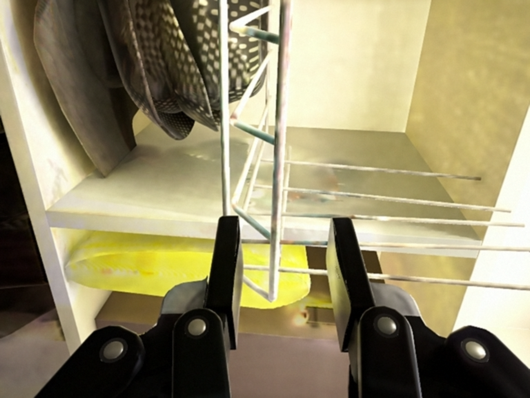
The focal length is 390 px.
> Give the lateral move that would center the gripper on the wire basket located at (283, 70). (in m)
right 0.001 metres
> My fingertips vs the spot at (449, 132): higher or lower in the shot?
lower
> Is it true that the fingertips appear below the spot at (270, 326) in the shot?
no
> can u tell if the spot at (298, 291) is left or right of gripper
right
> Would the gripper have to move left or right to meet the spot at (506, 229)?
right
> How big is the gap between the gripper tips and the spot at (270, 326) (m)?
approx. 0.366 metres
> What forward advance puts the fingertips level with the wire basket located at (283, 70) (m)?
approx. 0.053 metres
